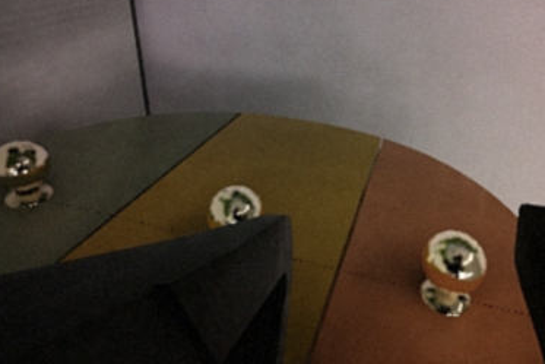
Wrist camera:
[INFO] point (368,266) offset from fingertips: left 0.0 centimeters / down 3.6 centimeters / forward 4.7 centimeters
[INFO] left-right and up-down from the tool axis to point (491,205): right 5.7 centimeters / down 3.3 centimeters
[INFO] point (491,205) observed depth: 18.1 centimeters
